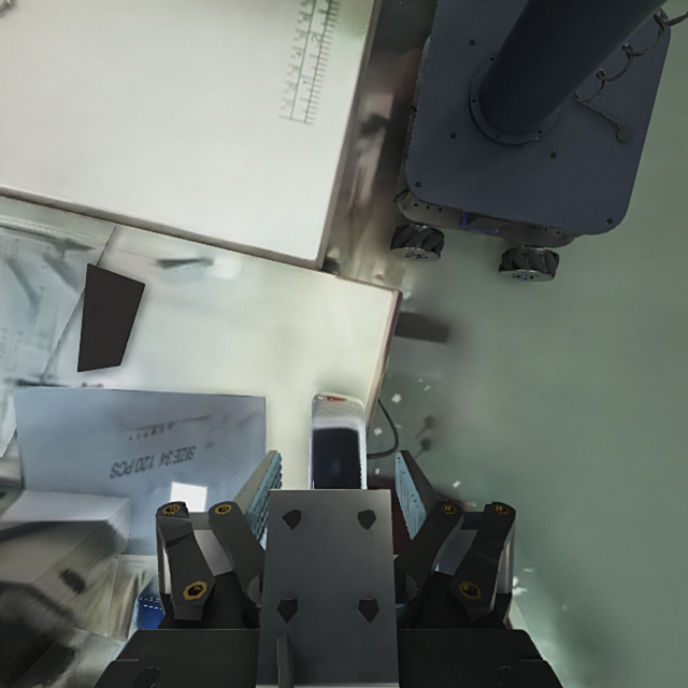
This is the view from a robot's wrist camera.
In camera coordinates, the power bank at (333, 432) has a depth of 8.4 inches.
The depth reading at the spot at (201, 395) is 9.0 inches.
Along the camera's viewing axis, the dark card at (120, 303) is 8.7 inches out.
